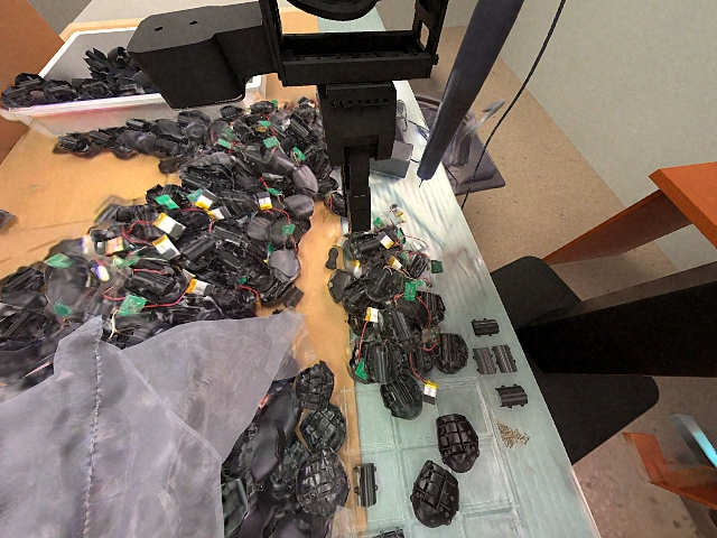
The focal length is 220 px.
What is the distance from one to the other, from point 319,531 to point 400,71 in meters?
0.436

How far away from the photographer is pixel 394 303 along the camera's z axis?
0.314 meters

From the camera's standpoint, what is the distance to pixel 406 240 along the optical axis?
416mm

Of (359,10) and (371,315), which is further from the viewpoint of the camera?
(371,315)

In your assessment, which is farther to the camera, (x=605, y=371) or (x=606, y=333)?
(x=605, y=371)

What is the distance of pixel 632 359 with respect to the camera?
45.9cm

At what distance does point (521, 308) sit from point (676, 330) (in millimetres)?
413

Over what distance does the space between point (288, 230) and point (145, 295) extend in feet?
0.686

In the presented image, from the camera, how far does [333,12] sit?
12.3cm

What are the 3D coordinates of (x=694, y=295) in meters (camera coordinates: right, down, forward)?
(0.538, 0.042, 0.347)

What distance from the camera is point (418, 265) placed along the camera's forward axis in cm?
39.4

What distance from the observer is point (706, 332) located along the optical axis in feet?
1.149

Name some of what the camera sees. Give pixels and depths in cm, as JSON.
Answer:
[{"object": "black cover", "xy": [366, 490], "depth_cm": 26.8}, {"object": "black housing", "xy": [317, 476], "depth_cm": 26.2}]

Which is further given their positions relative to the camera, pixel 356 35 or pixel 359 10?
pixel 356 35

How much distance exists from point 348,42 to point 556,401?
98.8cm

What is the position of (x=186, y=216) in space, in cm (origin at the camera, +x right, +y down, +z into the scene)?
(-25.9, -7.9, 32.7)

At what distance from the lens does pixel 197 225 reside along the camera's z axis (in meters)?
0.341

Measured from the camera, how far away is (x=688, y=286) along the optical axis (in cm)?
36.2
